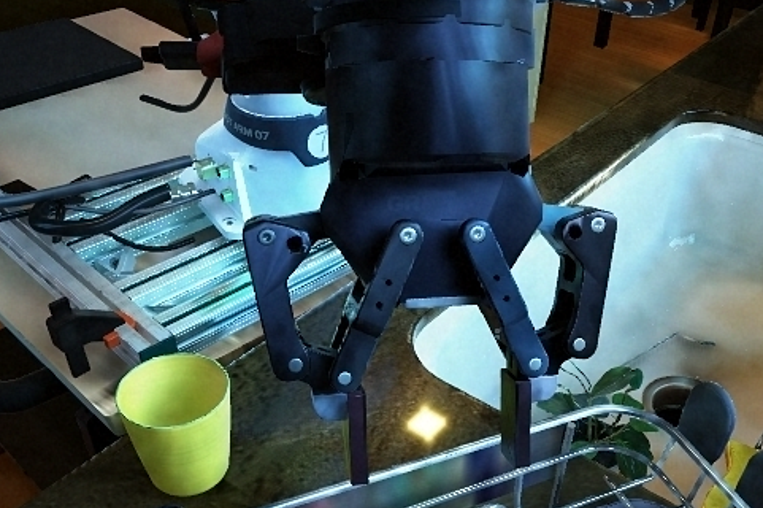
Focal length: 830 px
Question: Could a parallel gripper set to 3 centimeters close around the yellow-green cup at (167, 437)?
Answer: no

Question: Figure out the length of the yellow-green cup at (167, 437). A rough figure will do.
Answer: Somewhere around 10 centimeters.

